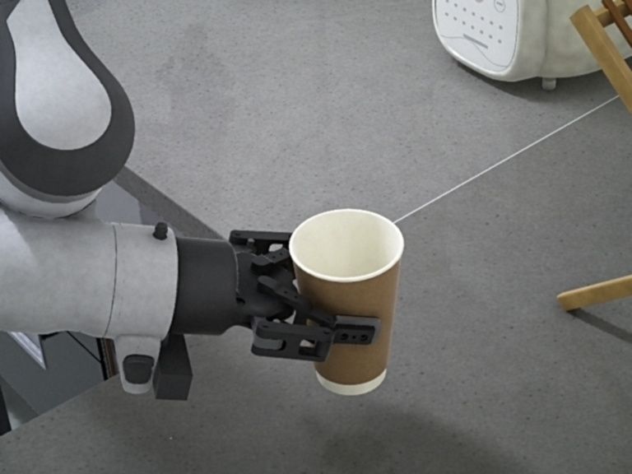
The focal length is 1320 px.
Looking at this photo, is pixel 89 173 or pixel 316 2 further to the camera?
pixel 316 2

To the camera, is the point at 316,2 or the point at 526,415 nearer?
the point at 526,415

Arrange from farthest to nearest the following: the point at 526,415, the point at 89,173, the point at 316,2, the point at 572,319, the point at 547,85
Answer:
the point at 316,2, the point at 547,85, the point at 572,319, the point at 526,415, the point at 89,173

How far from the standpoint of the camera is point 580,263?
4.259 ft

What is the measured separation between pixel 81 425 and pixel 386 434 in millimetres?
265

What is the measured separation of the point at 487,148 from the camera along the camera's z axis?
58.31 inches

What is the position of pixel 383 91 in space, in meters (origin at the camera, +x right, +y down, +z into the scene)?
(0.082, -0.176, 1.599)

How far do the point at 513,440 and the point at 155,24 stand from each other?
905 millimetres

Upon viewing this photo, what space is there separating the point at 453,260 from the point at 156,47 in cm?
60.5

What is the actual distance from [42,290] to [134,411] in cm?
24.5

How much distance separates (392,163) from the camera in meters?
1.467

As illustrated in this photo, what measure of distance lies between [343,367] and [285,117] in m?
0.557

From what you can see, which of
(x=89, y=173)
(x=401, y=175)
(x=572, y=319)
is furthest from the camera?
(x=401, y=175)

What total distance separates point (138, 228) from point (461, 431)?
332 millimetres

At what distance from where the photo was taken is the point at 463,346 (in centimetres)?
120.6

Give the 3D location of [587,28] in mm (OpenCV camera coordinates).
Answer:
(222, -171, 1082)

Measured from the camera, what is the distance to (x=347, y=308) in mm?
1019

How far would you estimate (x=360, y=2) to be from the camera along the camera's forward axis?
1803 millimetres

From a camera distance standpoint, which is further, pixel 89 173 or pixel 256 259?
pixel 256 259

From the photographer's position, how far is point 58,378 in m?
2.044

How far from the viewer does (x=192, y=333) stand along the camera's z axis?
1.016 m

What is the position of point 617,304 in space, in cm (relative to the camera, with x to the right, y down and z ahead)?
(28.4, 6.3, 124.4)

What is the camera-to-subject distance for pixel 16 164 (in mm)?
893
